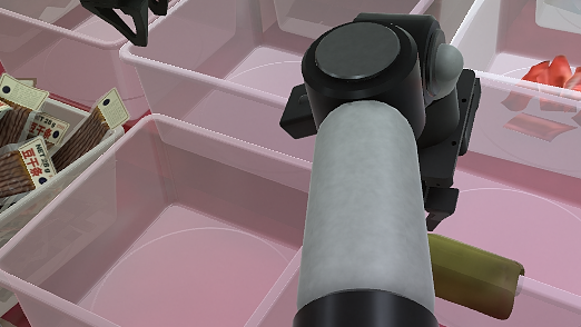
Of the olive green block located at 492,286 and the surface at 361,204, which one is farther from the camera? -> the olive green block located at 492,286
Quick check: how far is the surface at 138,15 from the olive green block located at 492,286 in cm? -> 42.3cm
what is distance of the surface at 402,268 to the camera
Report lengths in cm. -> 32.7cm
